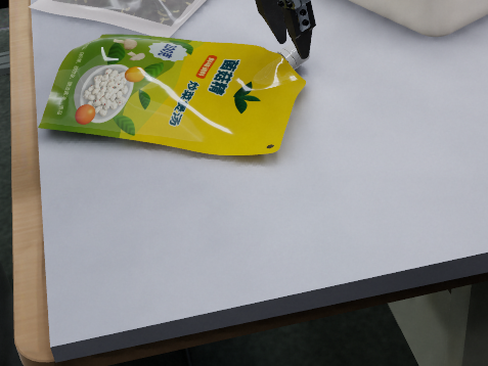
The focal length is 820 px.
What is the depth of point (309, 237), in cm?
55.0
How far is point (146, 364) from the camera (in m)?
1.23
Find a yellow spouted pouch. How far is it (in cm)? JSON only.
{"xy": [215, 93], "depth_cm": 68.3}
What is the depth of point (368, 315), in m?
1.25
